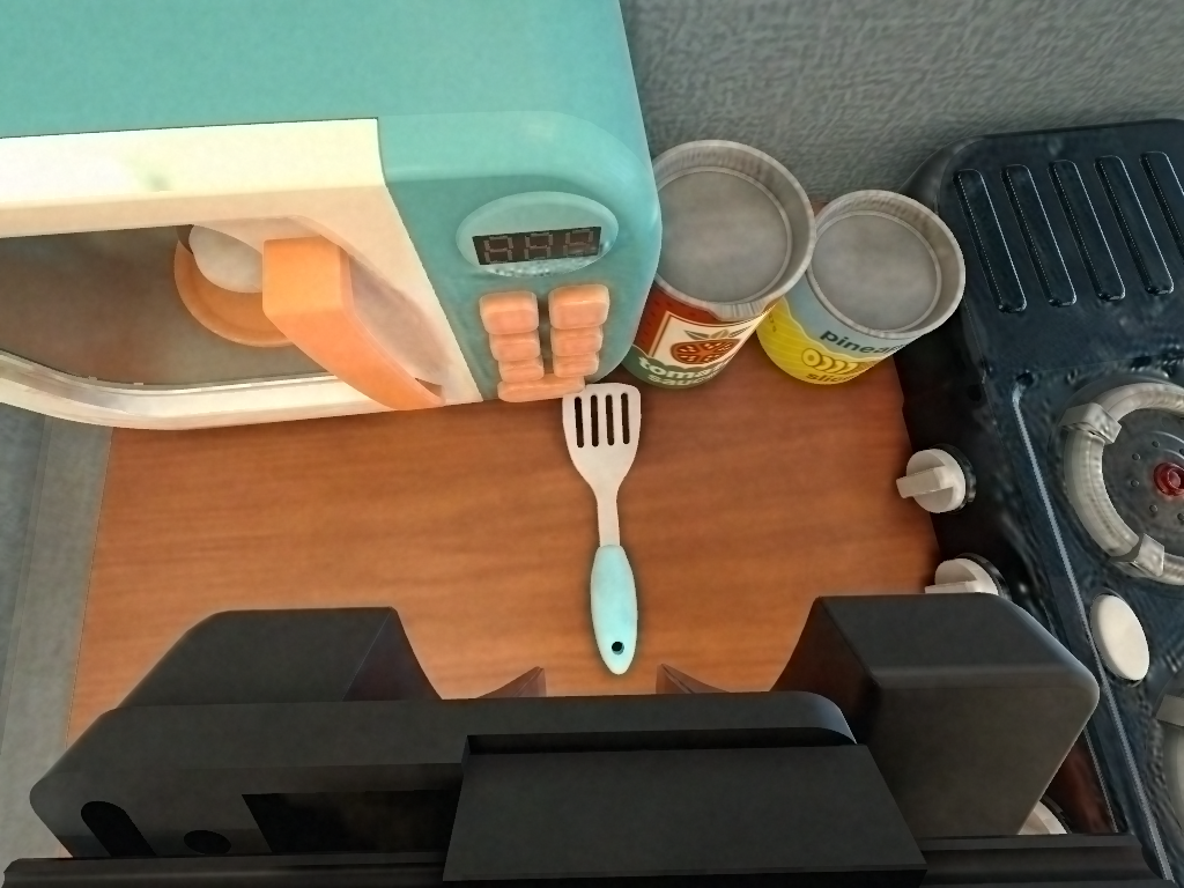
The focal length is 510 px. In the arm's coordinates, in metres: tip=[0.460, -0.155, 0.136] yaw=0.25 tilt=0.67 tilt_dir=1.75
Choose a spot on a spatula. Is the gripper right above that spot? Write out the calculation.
Spatula: pixel (607, 604)
Where the gripper would land: (589, 640)
Error right in the picture ≈ 0.008 m
Error up in the picture ≈ 0.015 m
Picture right, in the arm's axes = (cos(yaw), sin(yaw)) = (cos(0.25), sin(0.25)) = (0.969, 0.247)
Picture up, in the arm's axes = (-sin(yaw), cos(yaw)) = (-0.247, 0.969)
Move = error right · picture right + error up · picture up = 0.008 · (0.969, 0.247) + 0.015 · (-0.247, 0.969) = (0.004, 0.017) m
Target = tip + move = (0.460, -0.155) + (0.004, 0.017) = (0.464, -0.138) m
Distance to move = √(0.004² + 0.017²) = 0.017 m
Lined up (within 0.02 m)? 0.017 < 0.02, so yes
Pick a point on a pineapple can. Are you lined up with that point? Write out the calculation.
Pineapple can: pixel (897, 248)
Where the gripper would land: (589, 640)
Error right in the picture ≈ 0.131 m
Error up in the picture ≈ 0.158 m
Picture right, in the arm's axes = (cos(yaw), sin(yaw)) = (cos(0.25), sin(0.25)) = (0.969, 0.247)
Picture up, in the arm's axes = (-sin(yaw), cos(yaw)) = (-0.247, 0.969)
Move = error right · picture right + error up · picture up = 0.131 · (0.969, 0.247) + 0.158 · (-0.247, 0.969) = (0.088, 0.185) m
Target = tip + move = (0.460, -0.155) + (0.088, 0.185) = (0.548, 0.030) m
Distance to move = √(0.088² + 0.185²) = 0.205 m
Lined up (within 0.02 m)? 0.205 ≥ 0.02, so no
